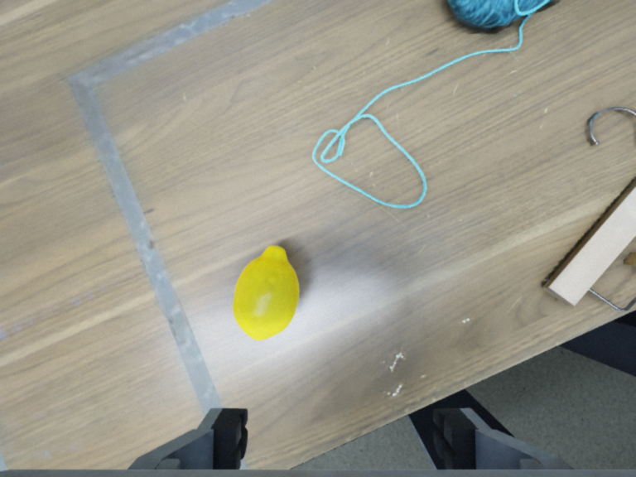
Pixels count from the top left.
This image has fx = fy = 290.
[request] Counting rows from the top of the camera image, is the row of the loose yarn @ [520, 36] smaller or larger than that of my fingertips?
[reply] Smaller.
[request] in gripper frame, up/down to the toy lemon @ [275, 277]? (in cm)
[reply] Up: 5 cm.
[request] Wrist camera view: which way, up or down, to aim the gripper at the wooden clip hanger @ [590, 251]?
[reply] Up.
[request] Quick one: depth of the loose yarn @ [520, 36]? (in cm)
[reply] Around 31 cm.
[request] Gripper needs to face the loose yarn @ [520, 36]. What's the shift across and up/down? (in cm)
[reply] Right: 20 cm and up: 30 cm.
